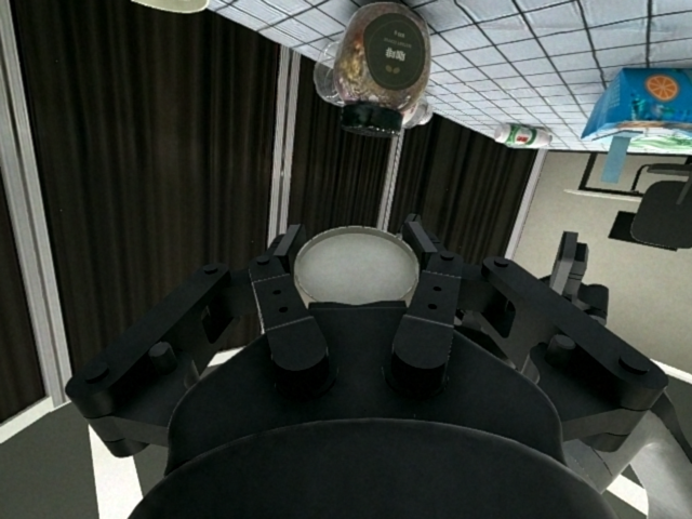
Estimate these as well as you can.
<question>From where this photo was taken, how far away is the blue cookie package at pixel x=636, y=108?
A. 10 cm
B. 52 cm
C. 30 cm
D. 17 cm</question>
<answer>C. 30 cm</answer>
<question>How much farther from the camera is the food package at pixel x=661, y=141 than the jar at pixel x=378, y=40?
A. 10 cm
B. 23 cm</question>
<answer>A. 10 cm</answer>
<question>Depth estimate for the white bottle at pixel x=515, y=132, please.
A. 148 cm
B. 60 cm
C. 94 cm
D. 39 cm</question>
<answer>B. 60 cm</answer>
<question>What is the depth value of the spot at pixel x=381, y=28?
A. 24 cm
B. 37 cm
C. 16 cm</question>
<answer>A. 24 cm</answer>
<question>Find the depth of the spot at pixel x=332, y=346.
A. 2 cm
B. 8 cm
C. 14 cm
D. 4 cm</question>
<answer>B. 8 cm</answer>
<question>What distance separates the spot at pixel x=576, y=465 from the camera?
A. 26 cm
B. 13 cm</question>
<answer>A. 26 cm</answer>
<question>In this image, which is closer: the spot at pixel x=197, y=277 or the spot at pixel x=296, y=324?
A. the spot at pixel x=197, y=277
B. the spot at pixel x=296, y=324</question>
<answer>B. the spot at pixel x=296, y=324</answer>
